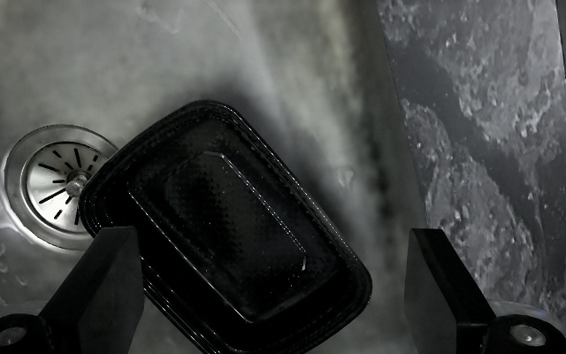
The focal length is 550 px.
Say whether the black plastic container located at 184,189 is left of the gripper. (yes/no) yes
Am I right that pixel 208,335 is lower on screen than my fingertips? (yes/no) yes
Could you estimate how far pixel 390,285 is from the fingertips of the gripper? 38.1 cm
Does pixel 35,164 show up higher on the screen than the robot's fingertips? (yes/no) yes
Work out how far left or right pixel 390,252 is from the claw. right 9.5 cm
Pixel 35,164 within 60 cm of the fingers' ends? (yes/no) yes
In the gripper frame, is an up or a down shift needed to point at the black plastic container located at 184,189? down
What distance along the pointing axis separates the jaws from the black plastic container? 31.9 cm
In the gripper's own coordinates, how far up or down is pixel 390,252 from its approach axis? down 15.6 cm
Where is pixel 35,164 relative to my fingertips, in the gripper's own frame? left 21.0 cm, down 8.3 cm, forward 33.5 cm
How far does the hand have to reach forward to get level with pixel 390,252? 31.3 cm
